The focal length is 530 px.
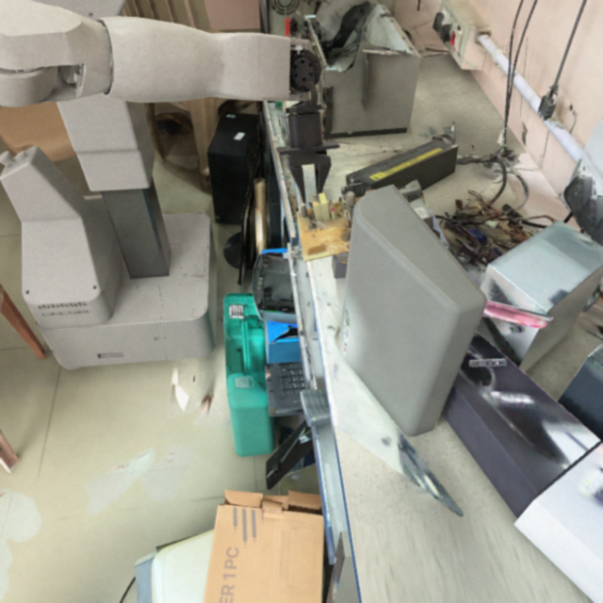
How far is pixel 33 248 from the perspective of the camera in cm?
146.4

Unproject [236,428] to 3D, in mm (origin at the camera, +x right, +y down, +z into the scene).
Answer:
(-171, 335, 1397)

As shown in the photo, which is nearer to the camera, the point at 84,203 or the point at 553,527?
the point at 553,527

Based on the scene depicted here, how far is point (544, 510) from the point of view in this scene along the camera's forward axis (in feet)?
1.73

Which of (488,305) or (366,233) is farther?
(488,305)

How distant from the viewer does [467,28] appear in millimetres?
1206

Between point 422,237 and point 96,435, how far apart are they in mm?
1331

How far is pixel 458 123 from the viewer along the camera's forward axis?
1164mm

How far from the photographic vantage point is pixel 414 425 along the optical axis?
63.6 cm

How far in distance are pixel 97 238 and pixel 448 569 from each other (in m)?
1.31

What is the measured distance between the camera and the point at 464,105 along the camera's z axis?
1.22 metres

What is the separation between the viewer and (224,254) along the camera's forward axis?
205.7 centimetres

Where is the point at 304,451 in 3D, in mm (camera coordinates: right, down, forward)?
(8, 342, 1202)

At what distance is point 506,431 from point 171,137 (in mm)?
2457

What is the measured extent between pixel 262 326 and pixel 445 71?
839mm

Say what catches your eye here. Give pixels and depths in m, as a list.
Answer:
- wall switchboard (464, 18): 1.226 m
- standing grey cover (395, 281): 0.540 m

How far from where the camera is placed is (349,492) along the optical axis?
2.005 feet

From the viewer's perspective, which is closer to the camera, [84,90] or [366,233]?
[366,233]
